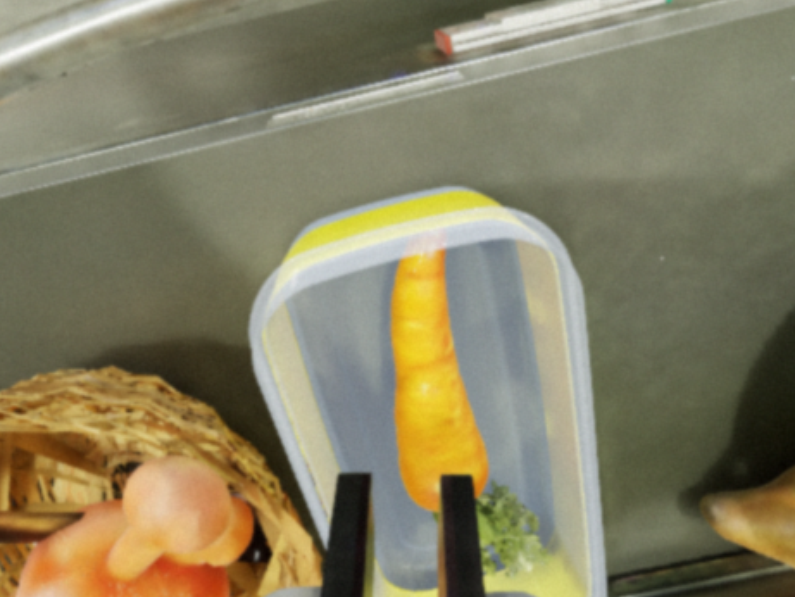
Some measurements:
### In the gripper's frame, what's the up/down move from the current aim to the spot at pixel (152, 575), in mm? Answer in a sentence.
In the gripper frame, the vertical correction needed to align with the spot at pixel (152, 575) is 110 mm down.

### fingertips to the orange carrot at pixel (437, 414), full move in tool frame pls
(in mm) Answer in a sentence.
The fingertips will meet the orange carrot at pixel (437, 414) after a gripper-frame move of 12 mm right, 61 mm down and 118 mm forward.

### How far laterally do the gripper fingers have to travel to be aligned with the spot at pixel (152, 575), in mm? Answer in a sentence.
The arm's lateral step to align the jaws with the spot at pixel (152, 575) is 103 mm left.

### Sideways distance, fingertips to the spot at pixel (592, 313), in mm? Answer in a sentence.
Compared with the fingertips, the spot at pixel (592, 313) sits off to the side by 87 mm right.

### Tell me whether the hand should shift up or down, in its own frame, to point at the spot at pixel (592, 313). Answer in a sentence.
In the gripper's frame, pointing straight at the spot at pixel (592, 313) requires the gripper to move down.

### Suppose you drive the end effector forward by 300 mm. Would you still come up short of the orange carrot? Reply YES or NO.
NO.

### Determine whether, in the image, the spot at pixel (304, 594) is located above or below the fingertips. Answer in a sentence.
In the image, the spot at pixel (304, 594) is below the fingertips.

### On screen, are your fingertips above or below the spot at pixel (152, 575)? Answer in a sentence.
The fingertips appear above the spot at pixel (152, 575) in the 2D image.

